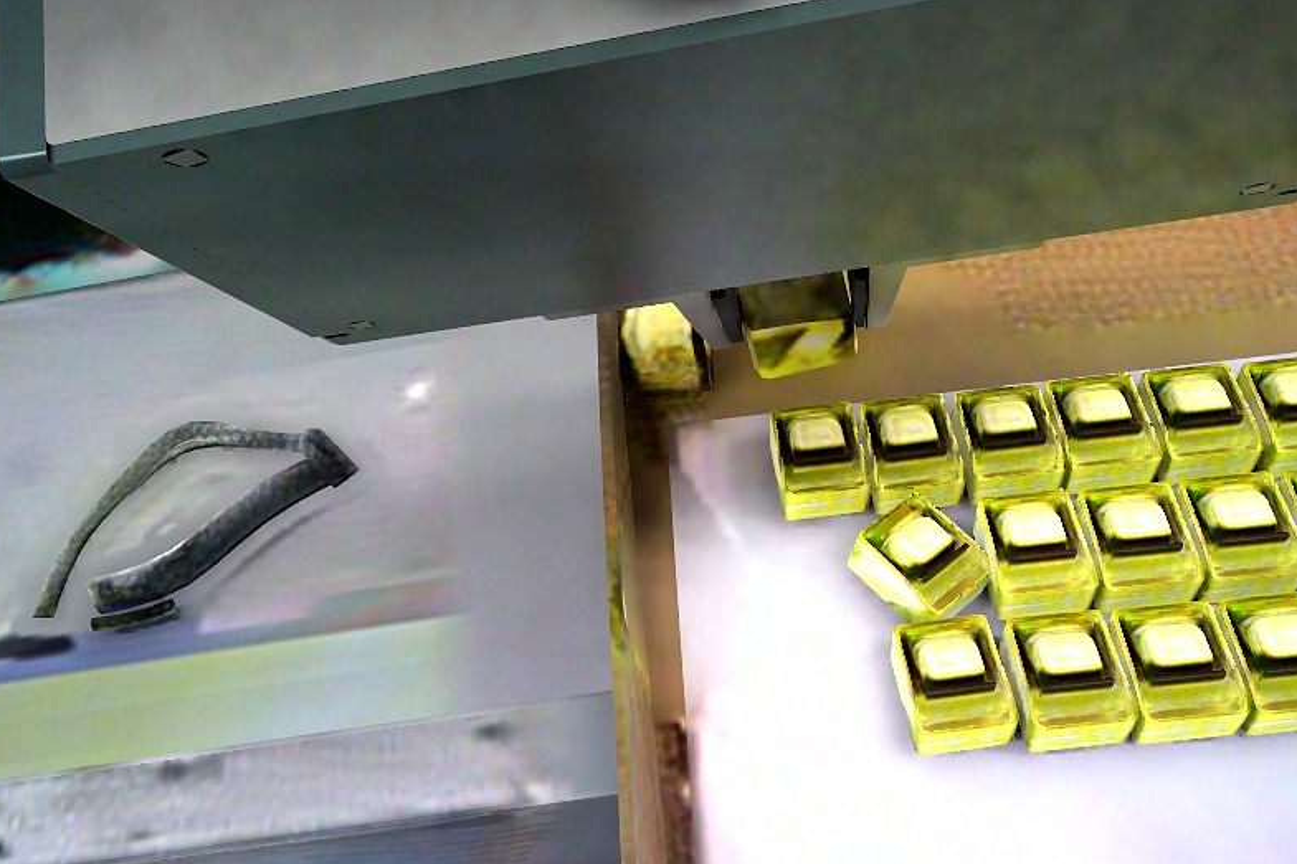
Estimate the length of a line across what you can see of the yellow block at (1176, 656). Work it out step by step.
Actual span ≈ 2.7 cm
Endpoints: (1164, 604), (1195, 738)
Apparent span = √((1195 − 1164)² + (738 − 604)²) = 138 px
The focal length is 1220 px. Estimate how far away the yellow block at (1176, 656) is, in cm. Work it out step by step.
Distance = focal length × actual span ÷ apparent span = 1220 × 2.7 ÷ 138 = 23.9 cm
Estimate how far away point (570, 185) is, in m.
0.142
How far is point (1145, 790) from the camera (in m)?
0.249
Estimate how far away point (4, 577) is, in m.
0.500
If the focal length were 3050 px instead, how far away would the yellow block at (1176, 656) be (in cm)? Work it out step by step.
Distance = focal length × actual span ÷ apparent span = 3050 × 2.7 ÷ 138 = 59.7 cm
